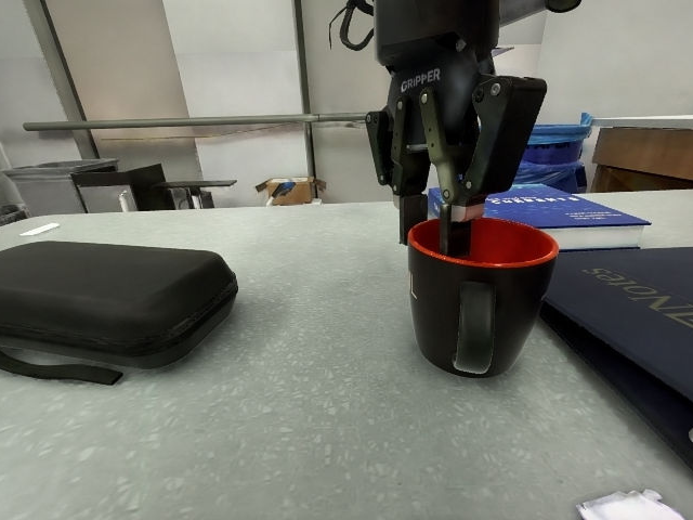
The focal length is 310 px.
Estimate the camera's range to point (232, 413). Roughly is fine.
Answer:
19 cm
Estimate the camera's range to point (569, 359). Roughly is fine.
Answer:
21 cm
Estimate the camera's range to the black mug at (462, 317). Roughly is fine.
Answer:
15 cm
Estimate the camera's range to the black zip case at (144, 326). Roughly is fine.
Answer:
20 cm
